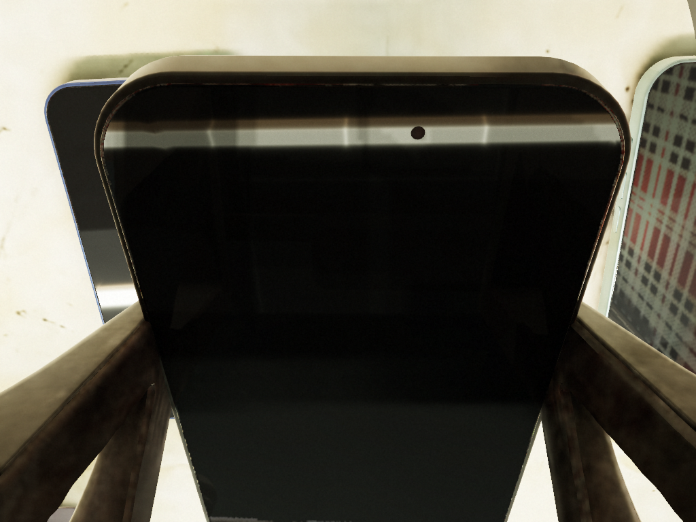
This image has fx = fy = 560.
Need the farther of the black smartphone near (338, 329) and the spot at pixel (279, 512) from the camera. spot at pixel (279, 512)
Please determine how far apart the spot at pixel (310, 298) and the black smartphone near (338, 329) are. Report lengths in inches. 0.3
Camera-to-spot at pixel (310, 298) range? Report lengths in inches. 3.5
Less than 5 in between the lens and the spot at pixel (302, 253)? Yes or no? Yes
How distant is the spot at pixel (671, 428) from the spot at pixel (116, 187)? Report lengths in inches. 3.0
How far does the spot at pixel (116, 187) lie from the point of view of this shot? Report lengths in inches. 3.0
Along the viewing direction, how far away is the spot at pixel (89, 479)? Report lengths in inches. 3.7
